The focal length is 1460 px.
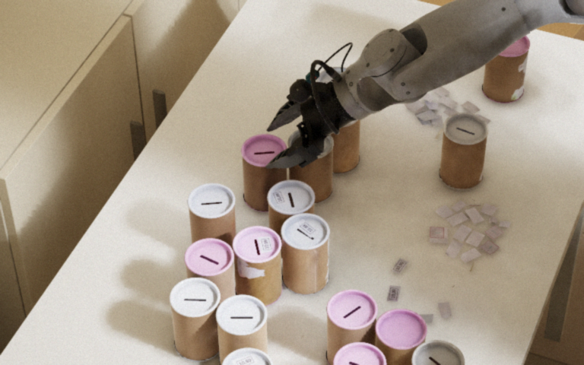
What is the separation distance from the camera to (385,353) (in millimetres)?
2031

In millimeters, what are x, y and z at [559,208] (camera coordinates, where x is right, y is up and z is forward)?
(428, -42, 2337)

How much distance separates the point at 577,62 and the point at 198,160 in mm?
704

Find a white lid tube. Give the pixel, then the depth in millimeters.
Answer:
(296, 262), 2166 millimeters

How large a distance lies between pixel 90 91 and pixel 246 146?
46.9 centimetres

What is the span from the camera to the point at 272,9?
8.866 ft

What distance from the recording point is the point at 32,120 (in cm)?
252.6

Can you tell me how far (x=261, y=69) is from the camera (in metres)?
2.584

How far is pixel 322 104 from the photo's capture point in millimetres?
2198

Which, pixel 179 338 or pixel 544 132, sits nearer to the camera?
pixel 179 338

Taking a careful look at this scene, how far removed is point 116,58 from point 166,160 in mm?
371

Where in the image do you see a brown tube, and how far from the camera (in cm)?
(507,90), 249.3 cm

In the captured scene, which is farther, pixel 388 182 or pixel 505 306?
pixel 388 182

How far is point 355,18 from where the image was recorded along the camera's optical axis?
105.55 inches

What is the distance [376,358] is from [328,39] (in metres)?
0.810

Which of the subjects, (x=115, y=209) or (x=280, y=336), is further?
(x=115, y=209)

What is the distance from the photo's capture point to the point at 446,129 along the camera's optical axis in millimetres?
2325

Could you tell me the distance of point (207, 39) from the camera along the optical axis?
313.0 cm

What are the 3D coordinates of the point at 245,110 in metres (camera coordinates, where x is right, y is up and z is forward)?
(-0.080, 0.124, 2.509)
